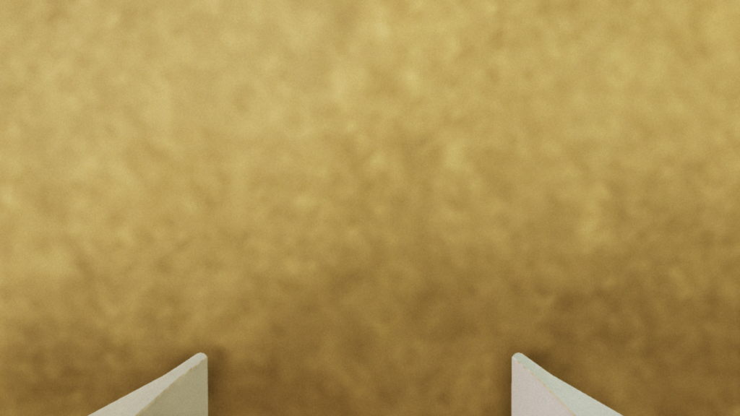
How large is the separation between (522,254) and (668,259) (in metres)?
0.034

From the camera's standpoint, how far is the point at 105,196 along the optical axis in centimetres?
13.5

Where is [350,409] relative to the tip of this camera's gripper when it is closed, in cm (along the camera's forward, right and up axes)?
(1.1, -0.2, -0.7)

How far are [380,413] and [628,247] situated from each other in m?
0.070

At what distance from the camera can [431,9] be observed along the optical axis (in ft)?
0.441

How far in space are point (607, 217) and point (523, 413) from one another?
1.97 inches

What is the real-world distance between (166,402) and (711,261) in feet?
0.401

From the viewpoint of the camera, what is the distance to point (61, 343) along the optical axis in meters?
0.137

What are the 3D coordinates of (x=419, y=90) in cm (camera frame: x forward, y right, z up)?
(13.5, 1.1, 2.7)

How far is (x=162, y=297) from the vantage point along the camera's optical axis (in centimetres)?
13.6

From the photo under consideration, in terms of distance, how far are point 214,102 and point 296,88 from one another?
0.063 feet

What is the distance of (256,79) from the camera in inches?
5.30

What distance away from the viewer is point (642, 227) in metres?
0.137

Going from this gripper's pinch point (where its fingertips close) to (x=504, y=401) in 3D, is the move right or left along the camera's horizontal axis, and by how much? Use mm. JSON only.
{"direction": "right", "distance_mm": 34}

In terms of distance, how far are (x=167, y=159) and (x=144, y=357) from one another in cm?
4.6

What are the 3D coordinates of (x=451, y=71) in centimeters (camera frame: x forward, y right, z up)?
(13.5, 1.9, 3.1)

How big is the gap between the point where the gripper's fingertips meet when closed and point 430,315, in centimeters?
2.4

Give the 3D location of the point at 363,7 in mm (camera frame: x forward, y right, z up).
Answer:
(134, -2, 46)

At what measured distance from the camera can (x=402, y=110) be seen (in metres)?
0.135

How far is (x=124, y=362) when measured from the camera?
13.7cm

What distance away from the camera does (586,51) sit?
135 mm
